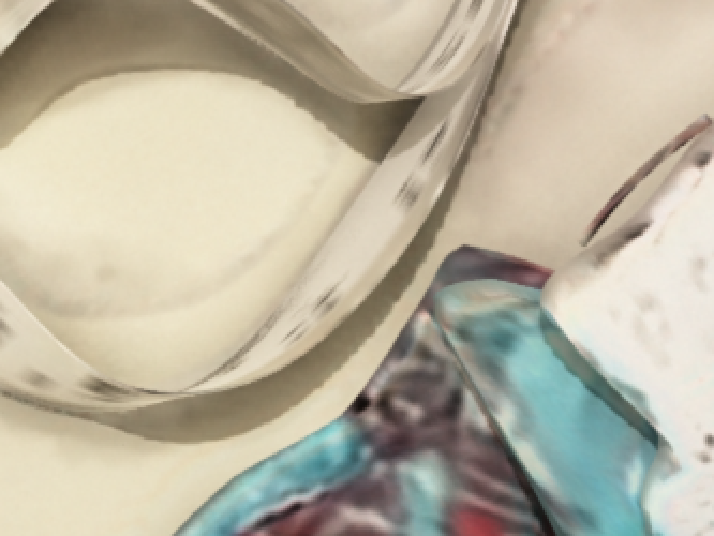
* **measured depth of the spot at pixel (404,170):** 21.1 centimeters
* **measured depth of the spot at pixel (423,481):** 21.6 centimeters
* **measured depth of the spot at pixel (494,470):** 21.3 centimeters
* **measured depth of the spot at pixel (637,376):** 19.4 centimeters
